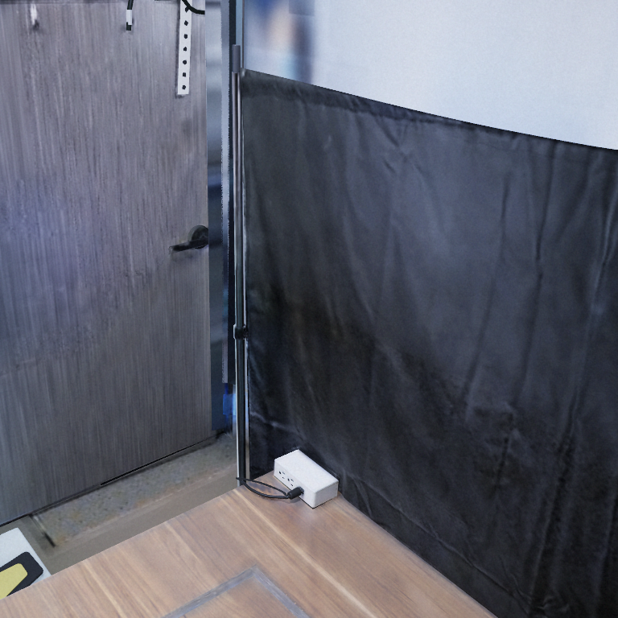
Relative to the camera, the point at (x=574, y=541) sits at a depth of 1.13 m.
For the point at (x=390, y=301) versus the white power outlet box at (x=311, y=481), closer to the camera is the point at (x=390, y=301).
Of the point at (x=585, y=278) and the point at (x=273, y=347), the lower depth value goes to the point at (x=585, y=278).
